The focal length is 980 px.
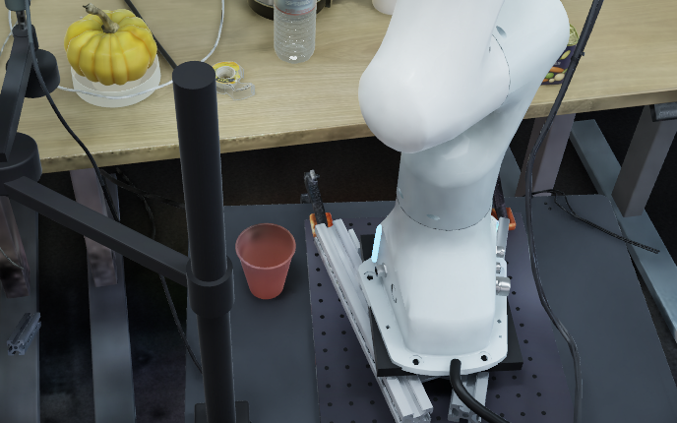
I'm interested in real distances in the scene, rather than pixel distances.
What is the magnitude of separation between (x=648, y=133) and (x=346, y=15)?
3.055 feet

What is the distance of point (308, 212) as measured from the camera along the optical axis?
1.382m

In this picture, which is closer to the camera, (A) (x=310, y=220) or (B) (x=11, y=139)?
(B) (x=11, y=139)

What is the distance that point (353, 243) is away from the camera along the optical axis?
4.217ft

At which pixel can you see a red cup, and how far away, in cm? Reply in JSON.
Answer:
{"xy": [265, 277], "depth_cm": 122.7}

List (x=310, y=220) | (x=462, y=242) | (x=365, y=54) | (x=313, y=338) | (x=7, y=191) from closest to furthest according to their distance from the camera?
(x=7, y=191) → (x=462, y=242) → (x=313, y=338) → (x=310, y=220) → (x=365, y=54)

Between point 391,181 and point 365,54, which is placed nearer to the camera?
point 365,54

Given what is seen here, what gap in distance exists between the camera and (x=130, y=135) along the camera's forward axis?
55.36 inches

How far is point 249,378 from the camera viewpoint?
1201 mm

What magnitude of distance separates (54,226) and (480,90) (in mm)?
1651

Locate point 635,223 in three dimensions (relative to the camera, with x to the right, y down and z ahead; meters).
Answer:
(0.721, 0.030, 2.392)

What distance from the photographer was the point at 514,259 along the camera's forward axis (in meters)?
1.327

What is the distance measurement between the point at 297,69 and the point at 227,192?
974 millimetres

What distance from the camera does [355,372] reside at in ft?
3.932

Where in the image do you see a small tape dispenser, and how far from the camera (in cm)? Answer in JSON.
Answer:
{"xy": [245, 90], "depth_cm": 145.8}

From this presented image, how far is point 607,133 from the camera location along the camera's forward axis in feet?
8.747

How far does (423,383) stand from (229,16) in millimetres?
725

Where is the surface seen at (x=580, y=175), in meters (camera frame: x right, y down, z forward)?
(0.627, -0.093, 2.553)

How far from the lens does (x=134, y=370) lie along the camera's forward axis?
209.7cm
